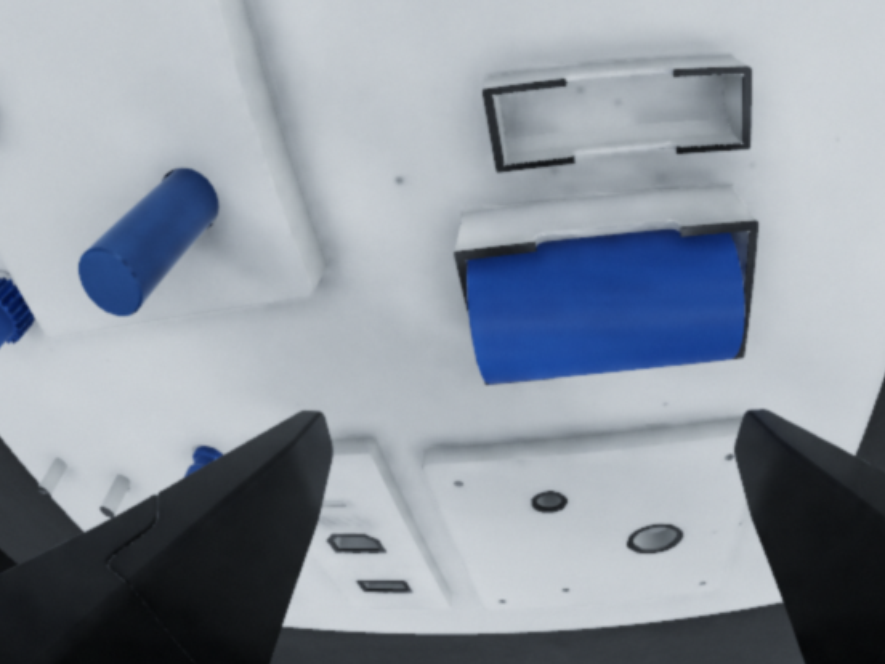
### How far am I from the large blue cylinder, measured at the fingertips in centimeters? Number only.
4.3

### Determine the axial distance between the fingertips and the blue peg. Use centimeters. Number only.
0.7

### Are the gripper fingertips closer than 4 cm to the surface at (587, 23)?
no

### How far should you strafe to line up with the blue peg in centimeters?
left by 7.8

